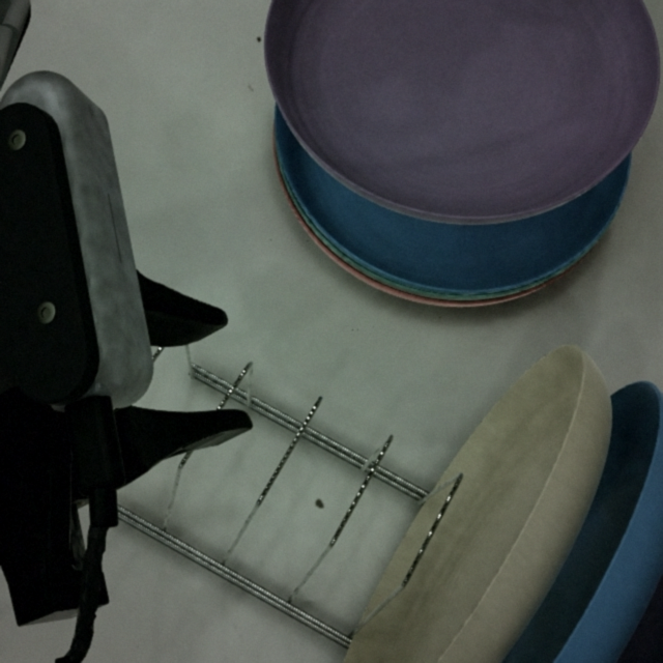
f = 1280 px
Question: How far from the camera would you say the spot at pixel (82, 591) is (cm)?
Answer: That's 30.2 centimeters.

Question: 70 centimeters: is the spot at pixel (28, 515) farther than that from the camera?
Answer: no

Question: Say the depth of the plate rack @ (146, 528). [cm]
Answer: 64.5 centimeters, roughly.

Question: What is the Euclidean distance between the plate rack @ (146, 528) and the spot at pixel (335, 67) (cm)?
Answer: roughly 25.6 centimeters

